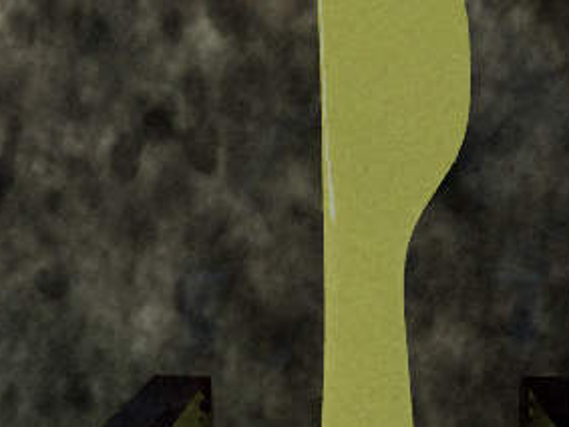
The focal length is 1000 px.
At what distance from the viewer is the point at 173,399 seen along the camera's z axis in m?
0.112

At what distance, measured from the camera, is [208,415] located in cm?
12.1

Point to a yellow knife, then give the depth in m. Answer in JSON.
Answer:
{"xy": [409, 121], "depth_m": 0.145}

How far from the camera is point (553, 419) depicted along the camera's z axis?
0.101 m

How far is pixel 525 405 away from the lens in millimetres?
117
